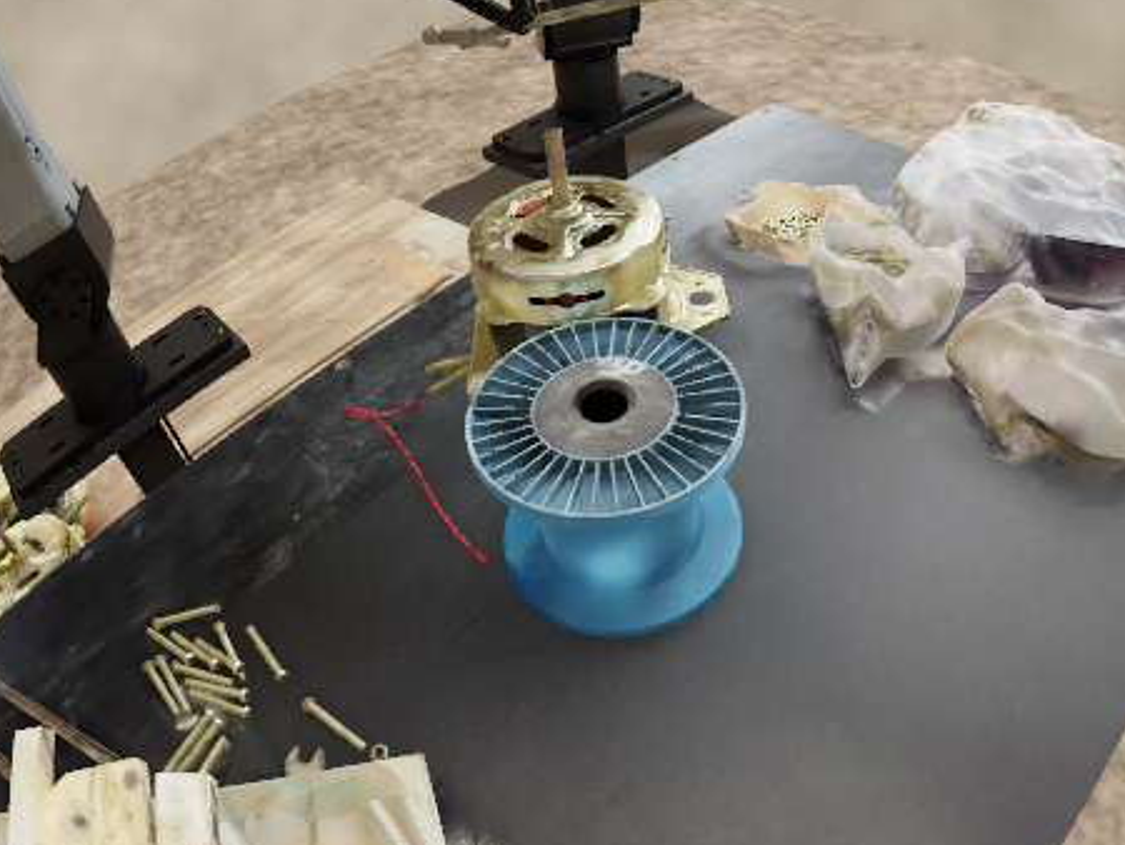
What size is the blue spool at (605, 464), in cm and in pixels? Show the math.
Physical size ≈ 15.5 cm
Edge pixels: (605, 317), (605, 636)
Size in pixels = 636 − 317 = 319 px
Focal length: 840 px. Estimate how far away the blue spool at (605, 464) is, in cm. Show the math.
Depth = focal length × physical size / size in pixels = 840 × 15.5 / 319 = 40.8 cm
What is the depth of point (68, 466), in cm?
48.0
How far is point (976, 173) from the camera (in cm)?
53.6
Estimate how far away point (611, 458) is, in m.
0.344
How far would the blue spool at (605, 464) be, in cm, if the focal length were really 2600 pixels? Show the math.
Depth = focal length × physical size / size in pixels = 2600 × 15.5 / 319 = 126.3 cm
